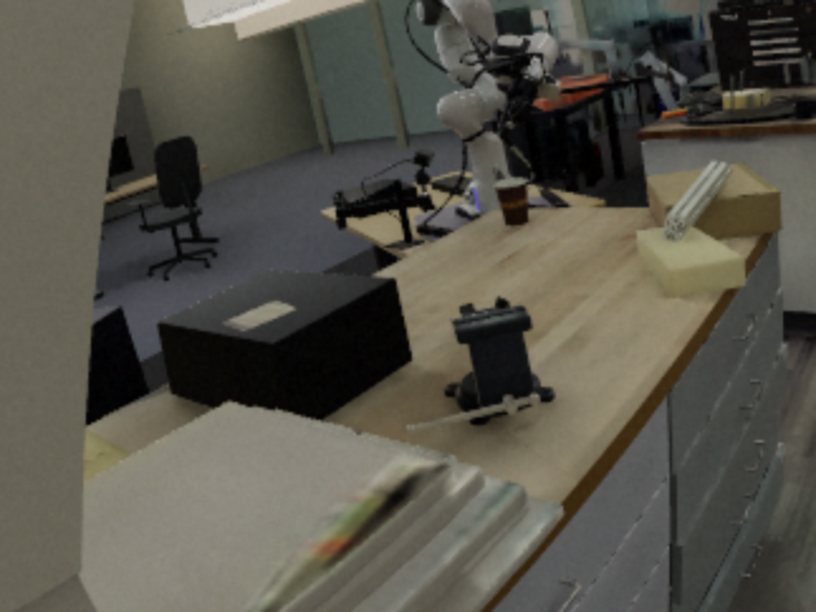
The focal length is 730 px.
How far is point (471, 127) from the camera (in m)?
2.156
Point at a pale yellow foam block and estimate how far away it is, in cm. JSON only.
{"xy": [713, 261], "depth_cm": 113.4}
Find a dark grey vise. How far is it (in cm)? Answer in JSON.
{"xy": [506, 380], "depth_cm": 86.0}
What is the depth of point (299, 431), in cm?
70.9
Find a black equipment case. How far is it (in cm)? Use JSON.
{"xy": [317, 327], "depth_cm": 101.5}
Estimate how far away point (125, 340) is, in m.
2.343
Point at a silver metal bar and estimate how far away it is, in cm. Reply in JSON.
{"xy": [685, 218], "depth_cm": 127.3}
